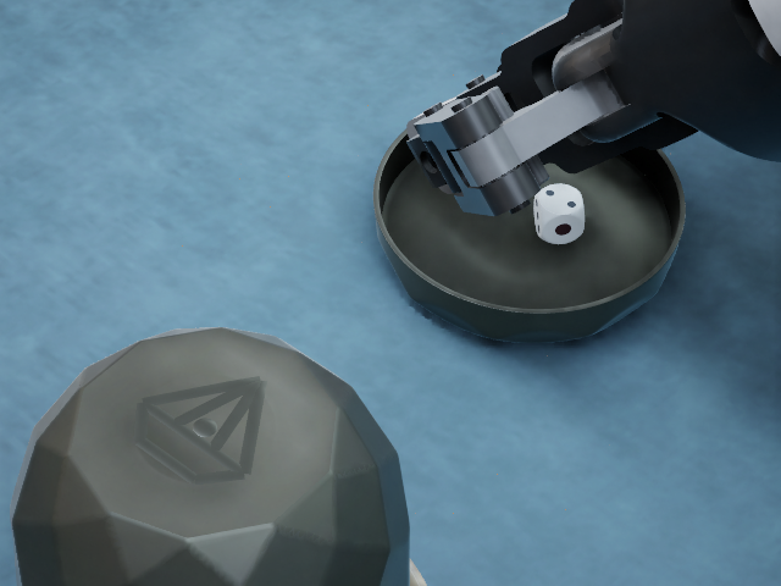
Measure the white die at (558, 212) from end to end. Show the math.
Actual span ~ 1.6 cm
Endpoints: (558, 183), (558, 243)
Span in pixels = 243 - 183 = 60 px
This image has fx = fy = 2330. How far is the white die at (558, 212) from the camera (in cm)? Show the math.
Distance = focal length * actual span / span in pixels = 2330 * 1.6 / 60 = 62.1 cm
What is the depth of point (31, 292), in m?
0.610
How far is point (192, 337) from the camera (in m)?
0.421
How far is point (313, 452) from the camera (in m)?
0.404
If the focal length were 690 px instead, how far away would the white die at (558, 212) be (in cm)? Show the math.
Distance = focal length * actual span / span in pixels = 690 * 1.6 / 60 = 18.4 cm
